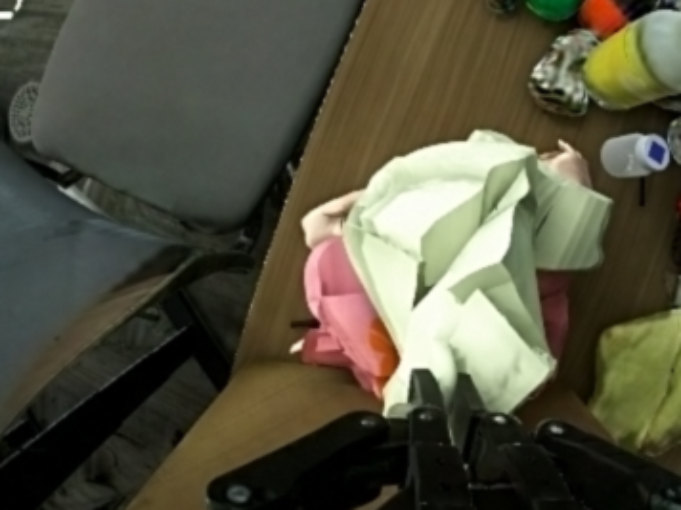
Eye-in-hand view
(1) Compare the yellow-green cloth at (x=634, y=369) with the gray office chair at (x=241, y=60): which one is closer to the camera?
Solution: The yellow-green cloth
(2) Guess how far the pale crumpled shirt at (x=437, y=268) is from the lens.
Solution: Approximately 167 mm
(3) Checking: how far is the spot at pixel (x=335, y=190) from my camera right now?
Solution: Approximately 378 mm
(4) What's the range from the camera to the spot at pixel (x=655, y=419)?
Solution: Approximately 338 mm
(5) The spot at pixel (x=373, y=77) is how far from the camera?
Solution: Approximately 361 mm
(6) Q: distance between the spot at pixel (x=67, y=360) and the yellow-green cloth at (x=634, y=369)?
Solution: Approximately 491 mm
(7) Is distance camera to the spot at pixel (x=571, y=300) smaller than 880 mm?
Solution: Yep
